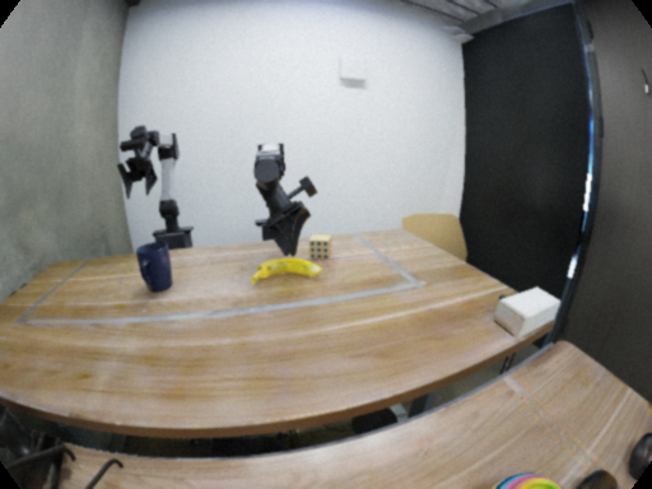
From where this photo was taken, how far away is the point at (145, 241) (millimeters)? Answer in a sentence.
Answer: It's about 1538 millimeters away.
Quick check: how far is the white box at (512, 311) from the cup at (159, 259) (millimeters)? Answer in a sentence.
Answer: My estimate is 725 millimeters.
How long would a straight line from the toy banana at (268, 269) to the patterned cube at (321, 245) be (millimeters)? Tell me briefly.
Answer: Somewhere around 178 millimeters.
i need the depth for the cup at (159, 259)
[millimeters] Tell me briefly.
Answer: Roughly 534 millimeters from the viewpoint.
